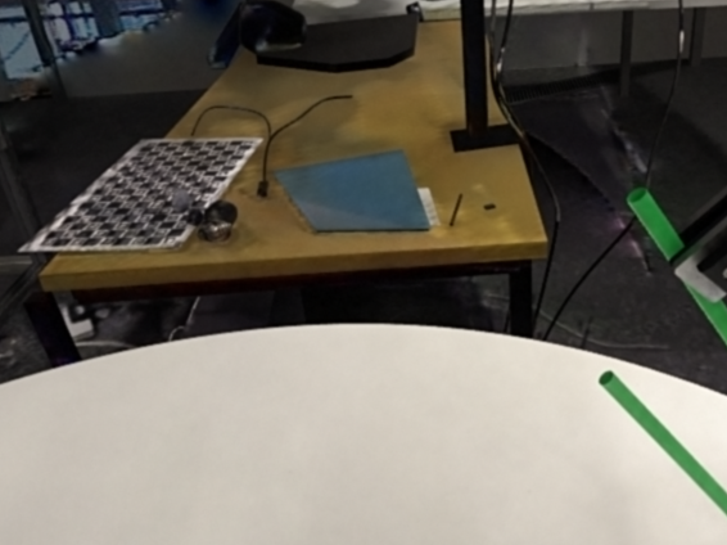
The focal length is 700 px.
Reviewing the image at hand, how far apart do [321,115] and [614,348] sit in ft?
3.171

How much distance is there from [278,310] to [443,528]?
35.26 inches

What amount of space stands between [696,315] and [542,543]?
1.500m

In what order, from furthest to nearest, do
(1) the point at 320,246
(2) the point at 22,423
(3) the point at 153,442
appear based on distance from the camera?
(1) the point at 320,246 > (2) the point at 22,423 > (3) the point at 153,442

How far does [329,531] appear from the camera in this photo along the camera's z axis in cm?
50.9

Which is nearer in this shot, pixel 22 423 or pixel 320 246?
pixel 22 423

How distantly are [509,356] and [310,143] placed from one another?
1.992ft

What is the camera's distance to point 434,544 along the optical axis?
0.486 meters

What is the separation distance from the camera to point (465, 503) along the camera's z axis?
1.668ft

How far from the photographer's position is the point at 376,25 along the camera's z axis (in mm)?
1709

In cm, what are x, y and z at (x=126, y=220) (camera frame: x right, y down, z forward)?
(-30.0, -7.1, 95.0)

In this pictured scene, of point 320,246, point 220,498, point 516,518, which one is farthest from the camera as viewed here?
point 320,246

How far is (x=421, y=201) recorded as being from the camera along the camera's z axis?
0.896 m

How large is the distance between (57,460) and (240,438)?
0.465 ft

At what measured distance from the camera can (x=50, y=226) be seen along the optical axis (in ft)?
3.137

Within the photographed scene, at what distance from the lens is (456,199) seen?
35.04 inches

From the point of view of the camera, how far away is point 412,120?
1.158 meters

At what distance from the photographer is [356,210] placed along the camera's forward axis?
891mm

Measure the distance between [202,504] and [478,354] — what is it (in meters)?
0.254

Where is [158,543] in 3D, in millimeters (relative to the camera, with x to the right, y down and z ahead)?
(-136, 181, 525)

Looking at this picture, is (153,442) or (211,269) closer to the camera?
(153,442)

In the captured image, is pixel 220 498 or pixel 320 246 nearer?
pixel 220 498

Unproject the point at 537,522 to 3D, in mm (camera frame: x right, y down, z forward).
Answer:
(120, 169, 486)
